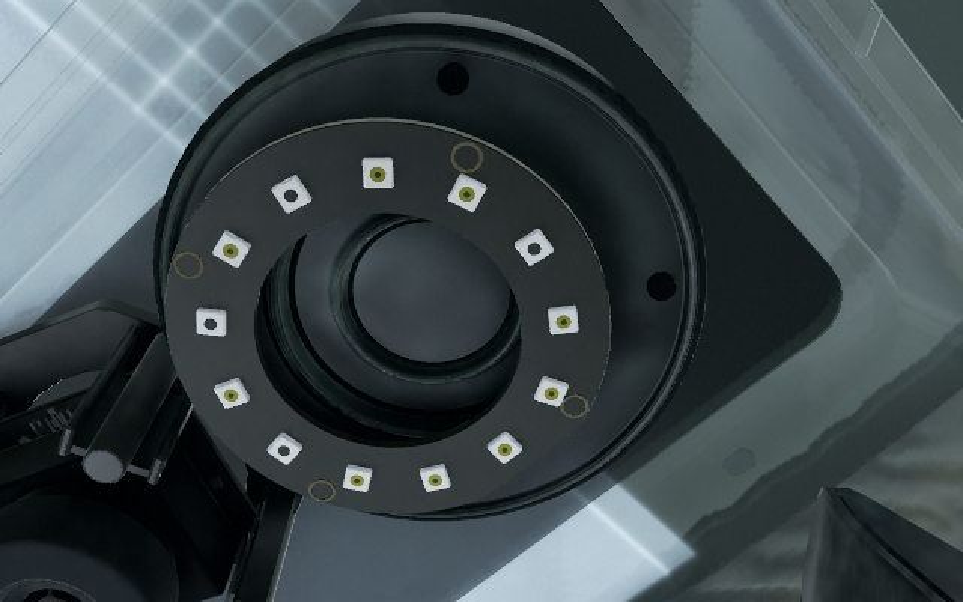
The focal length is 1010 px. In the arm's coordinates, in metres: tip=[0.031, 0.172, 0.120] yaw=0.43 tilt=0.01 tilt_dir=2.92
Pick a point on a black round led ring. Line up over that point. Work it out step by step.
Black round led ring: pixel (441, 185)
Going straight down, the gripper lands at: (397, 328)
Gap right in the image ~ 0.006 m
Gap up in the image ~ 0.023 m
Image right, in the arm's axes = (cos(yaw), sin(yaw)) = (cos(0.43), sin(0.43)) = (0.909, 0.417)
Image up, in the arm's axes = (-sin(yaw), cos(yaw)) = (-0.417, 0.909)
Move = gap right * image right + gap up * image up = 0.006 * (0.909, 0.417) + 0.023 * (-0.417, 0.909) = (-0.004, 0.023) m
Goal = tip + move = (0.031, 0.172) + (-0.004, 0.023) = (0.027, 0.195) m
Length of the move = sqrt((-0.004)**2 + 0.023**2) = 0.023 m
Already lined up (within 0.02 m)? 0.023 >= 0.02, so no
